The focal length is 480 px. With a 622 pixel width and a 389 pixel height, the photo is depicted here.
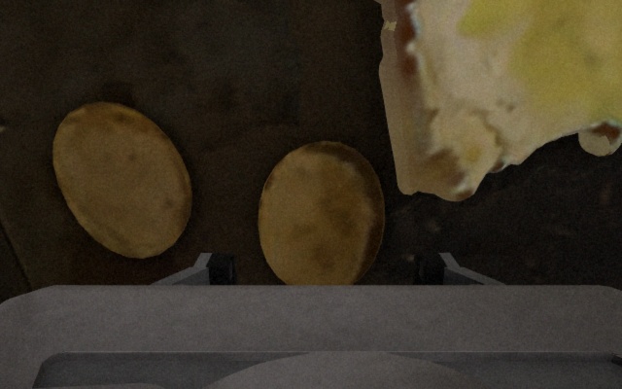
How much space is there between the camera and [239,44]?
0.809ft

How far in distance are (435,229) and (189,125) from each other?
15.1cm

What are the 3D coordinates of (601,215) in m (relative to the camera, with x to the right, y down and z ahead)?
(0.168, 0.012, 0.276)

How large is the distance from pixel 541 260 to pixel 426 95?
13.5 centimetres

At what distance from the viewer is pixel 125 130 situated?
24.9 cm

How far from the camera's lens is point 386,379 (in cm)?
7.2

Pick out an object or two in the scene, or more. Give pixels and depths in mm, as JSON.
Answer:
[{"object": "brown patty", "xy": [303, 239], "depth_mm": 267}]

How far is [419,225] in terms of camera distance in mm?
277

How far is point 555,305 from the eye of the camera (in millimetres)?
142

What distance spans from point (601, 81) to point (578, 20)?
0.03m

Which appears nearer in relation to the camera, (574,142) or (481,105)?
(481,105)

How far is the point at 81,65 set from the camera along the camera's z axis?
249mm

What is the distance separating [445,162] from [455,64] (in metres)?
0.05

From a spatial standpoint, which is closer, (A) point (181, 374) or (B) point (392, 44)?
(A) point (181, 374)

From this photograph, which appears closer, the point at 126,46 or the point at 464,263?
the point at 126,46

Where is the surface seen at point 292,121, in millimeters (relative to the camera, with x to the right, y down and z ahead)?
(-10, -40, 258)

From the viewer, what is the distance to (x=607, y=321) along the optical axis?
0.440 ft

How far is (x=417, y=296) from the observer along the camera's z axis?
0.15m
